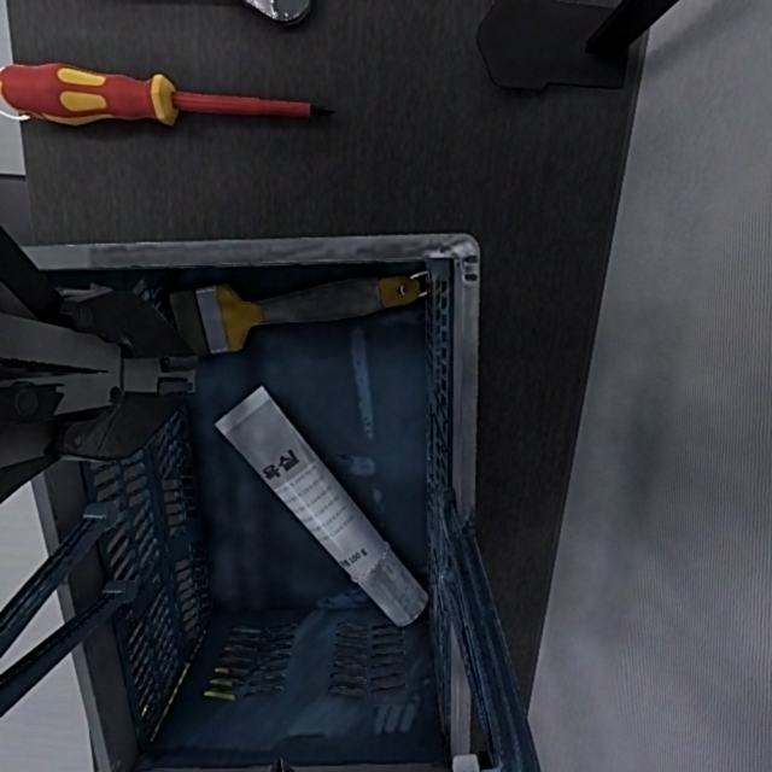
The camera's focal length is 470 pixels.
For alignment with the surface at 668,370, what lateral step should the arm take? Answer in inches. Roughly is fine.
right: 9 in
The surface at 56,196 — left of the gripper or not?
yes
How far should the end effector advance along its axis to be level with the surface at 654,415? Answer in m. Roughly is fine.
around 0.13 m
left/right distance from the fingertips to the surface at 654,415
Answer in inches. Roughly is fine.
right: 9 in
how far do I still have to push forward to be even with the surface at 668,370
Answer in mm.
around 124 mm
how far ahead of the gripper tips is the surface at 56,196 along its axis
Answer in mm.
around 151 mm
